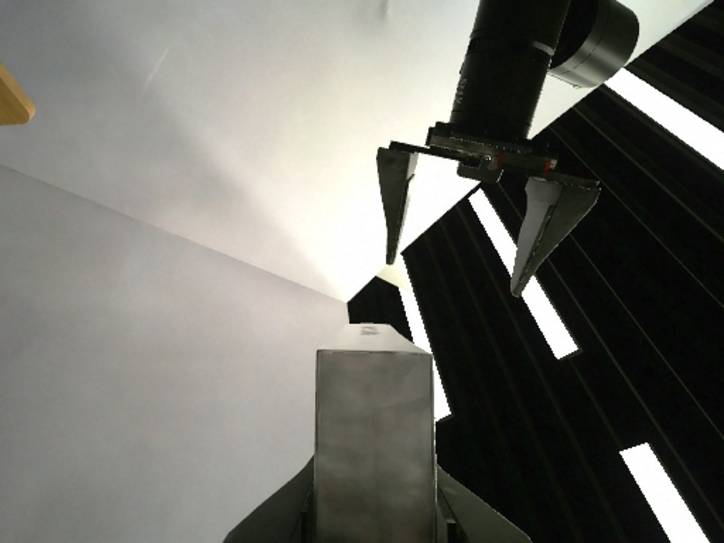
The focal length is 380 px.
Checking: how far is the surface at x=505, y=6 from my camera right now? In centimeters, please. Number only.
23.3
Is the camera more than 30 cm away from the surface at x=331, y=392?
no
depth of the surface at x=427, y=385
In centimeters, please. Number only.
13.8
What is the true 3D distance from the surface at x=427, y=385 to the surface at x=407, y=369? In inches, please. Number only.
0.4
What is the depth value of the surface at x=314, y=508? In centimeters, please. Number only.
13.4
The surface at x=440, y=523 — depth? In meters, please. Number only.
0.134
